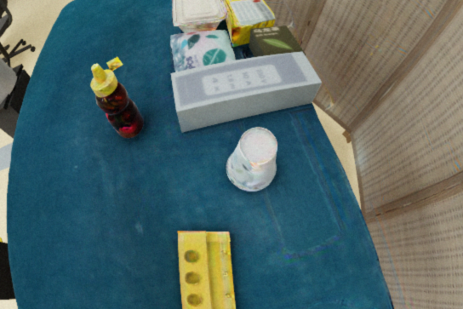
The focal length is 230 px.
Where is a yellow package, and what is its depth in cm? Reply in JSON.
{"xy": [239, 25], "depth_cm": 43.2}
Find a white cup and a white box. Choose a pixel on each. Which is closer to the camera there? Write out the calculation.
White cup: at (253, 144), depth ≈ 28.9 cm
White box: at (196, 99), depth ≈ 33.7 cm
Comparison: 28.9 < 33.7
Closer: white cup
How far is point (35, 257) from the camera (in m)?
0.237
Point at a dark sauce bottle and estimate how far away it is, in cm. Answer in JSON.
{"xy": [122, 106], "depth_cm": 29.5}
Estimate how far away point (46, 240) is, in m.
0.257
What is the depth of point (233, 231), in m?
0.318
